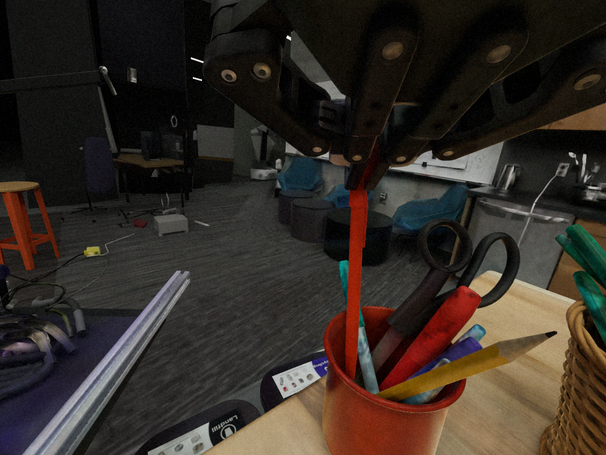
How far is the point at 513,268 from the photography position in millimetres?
198

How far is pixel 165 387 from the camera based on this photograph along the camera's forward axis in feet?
4.359

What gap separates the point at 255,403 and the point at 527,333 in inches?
50.36

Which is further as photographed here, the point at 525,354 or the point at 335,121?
the point at 525,354

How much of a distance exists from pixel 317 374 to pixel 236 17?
878 millimetres

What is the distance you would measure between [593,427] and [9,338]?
1.794 feet

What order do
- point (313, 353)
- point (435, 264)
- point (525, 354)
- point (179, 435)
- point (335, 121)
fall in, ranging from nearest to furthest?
point (335, 121) → point (435, 264) → point (525, 354) → point (179, 435) → point (313, 353)

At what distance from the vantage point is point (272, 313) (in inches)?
75.63

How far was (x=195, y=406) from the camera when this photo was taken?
4.098 feet

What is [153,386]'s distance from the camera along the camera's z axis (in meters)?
1.329

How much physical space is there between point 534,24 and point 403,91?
1.26 inches

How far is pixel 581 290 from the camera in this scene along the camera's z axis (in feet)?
0.606

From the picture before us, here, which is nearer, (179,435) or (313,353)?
(179,435)

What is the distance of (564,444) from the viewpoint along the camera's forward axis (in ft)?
0.587

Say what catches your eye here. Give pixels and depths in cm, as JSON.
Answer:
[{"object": "yellow pencil", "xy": [486, 359], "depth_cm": 10.7}, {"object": "black scissors", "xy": [414, 315], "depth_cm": 19.8}, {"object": "green marker", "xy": [595, 310], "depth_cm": 17.0}, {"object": "red pen", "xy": [353, 244], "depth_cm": 16.6}]

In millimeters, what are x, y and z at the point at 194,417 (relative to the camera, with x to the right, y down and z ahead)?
(-263, 460, 662)

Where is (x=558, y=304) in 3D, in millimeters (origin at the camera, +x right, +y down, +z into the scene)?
(371, 111, 395)

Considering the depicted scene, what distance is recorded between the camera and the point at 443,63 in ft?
0.247
